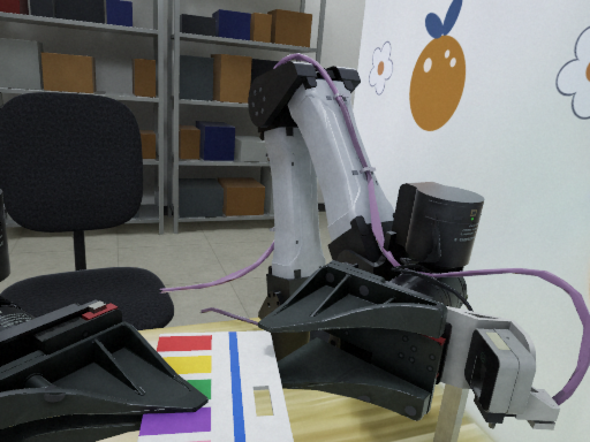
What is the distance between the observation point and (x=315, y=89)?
509 millimetres

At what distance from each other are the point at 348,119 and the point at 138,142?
1200mm

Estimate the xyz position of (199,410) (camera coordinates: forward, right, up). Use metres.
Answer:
(0.258, -0.054, -0.107)

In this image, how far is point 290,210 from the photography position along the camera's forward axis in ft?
1.92

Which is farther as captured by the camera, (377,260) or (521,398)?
(377,260)

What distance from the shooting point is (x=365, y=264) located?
438mm

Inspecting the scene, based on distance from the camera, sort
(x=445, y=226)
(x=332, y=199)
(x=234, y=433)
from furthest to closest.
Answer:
1. (x=332, y=199)
2. (x=445, y=226)
3. (x=234, y=433)

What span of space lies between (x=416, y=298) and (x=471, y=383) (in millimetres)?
71

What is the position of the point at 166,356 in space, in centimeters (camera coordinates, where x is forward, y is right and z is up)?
(30.3, -8.5, -9.0)

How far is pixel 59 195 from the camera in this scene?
1.44m

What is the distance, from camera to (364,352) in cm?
36.4

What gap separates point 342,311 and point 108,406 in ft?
0.52

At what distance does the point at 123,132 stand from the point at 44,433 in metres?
1.39

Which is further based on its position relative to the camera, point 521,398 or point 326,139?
point 326,139

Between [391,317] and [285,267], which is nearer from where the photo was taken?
[391,317]

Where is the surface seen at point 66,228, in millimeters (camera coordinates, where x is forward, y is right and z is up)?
(1469, -736, -24)

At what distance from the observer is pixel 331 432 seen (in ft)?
1.82

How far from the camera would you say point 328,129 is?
0.50 meters

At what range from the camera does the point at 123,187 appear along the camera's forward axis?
1526 mm

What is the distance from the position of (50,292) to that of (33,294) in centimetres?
4.1

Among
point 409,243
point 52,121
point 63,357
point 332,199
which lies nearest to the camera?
point 63,357

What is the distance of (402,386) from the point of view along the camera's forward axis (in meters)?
0.33

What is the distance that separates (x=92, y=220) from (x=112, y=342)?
132.8 cm
